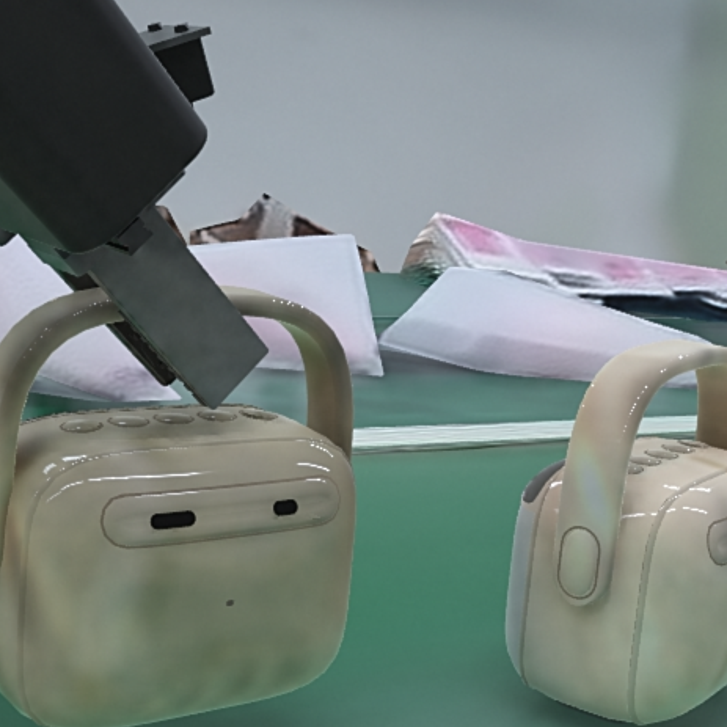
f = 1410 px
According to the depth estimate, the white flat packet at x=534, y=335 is 1128 mm from the camera.
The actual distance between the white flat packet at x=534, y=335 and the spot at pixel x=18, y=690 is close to 793 mm.
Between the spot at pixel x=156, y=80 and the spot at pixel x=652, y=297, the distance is 1252 mm.
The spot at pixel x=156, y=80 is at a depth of 306 mm.
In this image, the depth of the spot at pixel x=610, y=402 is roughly 438 mm.
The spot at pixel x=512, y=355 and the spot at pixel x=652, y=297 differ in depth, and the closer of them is the spot at pixel x=512, y=355.
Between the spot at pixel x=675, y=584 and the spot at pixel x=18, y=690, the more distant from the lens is the spot at pixel x=675, y=584.
